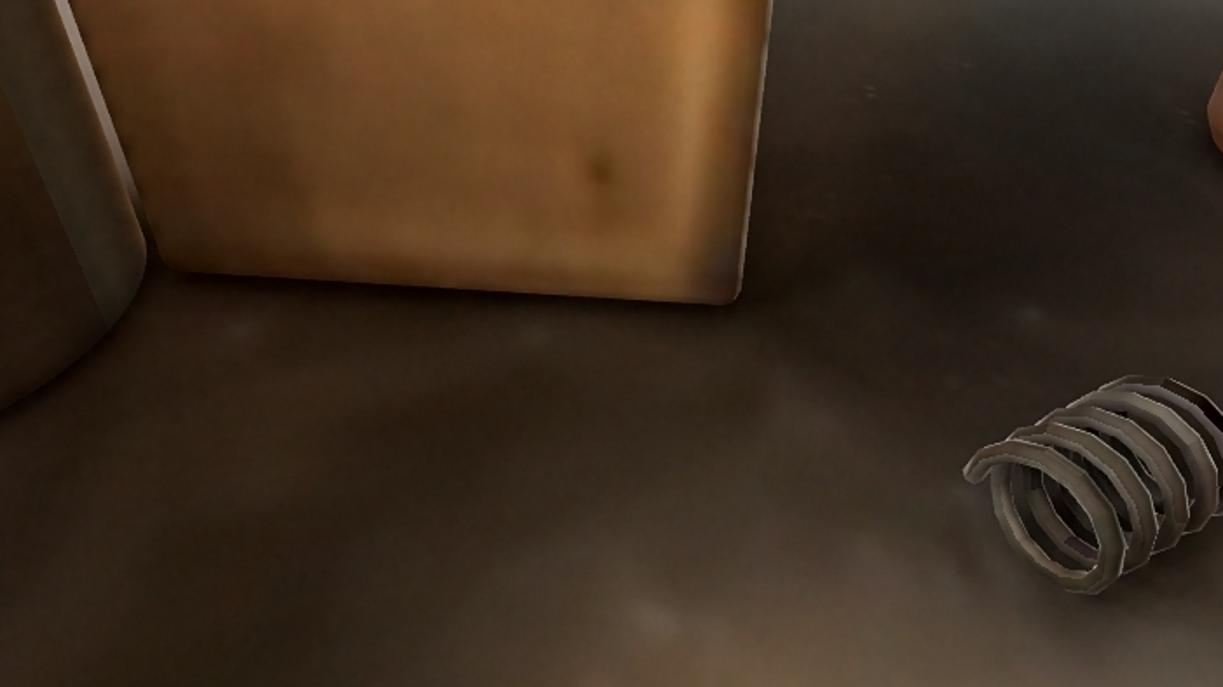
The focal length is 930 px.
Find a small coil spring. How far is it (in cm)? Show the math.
Position in the image: (1182, 515)
Opposite edges: (1008, 540), (1219, 410)
Size in pixels = √((1219 - 1008)² + (540 - 410)²) = 248 px
Real size ≈ 3.0 cm
Distance = focal length × real size / size in pixels = 930 × 3.0 / 248 = 11.2 cm
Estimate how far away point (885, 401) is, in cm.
14.7
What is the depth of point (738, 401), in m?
0.146
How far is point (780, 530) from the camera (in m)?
0.126
